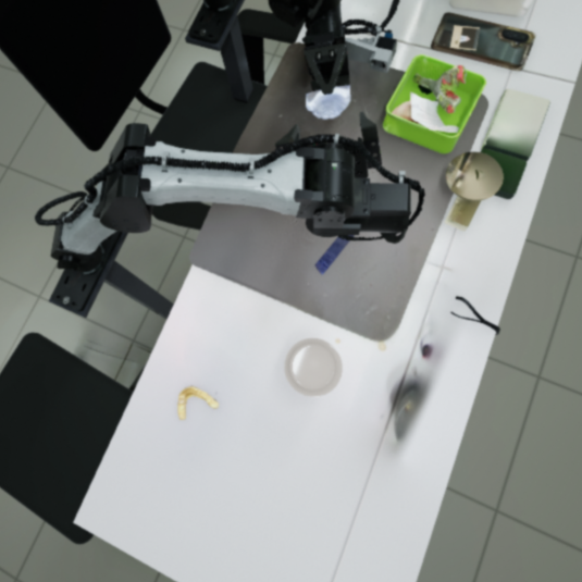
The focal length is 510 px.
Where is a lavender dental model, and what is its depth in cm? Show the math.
Pixel: (333, 100)
Edge pixels: (306, 108), (350, 99)
Apparent size = sqrt((350 - 306)**2 + (108 - 99)**2) = 45 px
Physical size ~ 7.0 cm
Depth = focal length * physical size / apparent size = 510 * 7.0 / 45 = 79.3 cm
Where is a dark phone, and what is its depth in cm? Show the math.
Pixel: (498, 49)
Edge pixels: (437, 29), (529, 52)
Apparent size = sqrt((529 - 437)**2 + (52 - 29)**2) = 95 px
Physical size ~ 17.5 cm
Depth = focal length * physical size / apparent size = 510 * 17.5 / 95 = 93.9 cm
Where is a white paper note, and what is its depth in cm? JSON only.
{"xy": [429, 113], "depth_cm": 93.1}
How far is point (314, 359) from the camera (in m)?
0.747
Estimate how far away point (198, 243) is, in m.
0.961
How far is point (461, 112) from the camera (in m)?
0.944
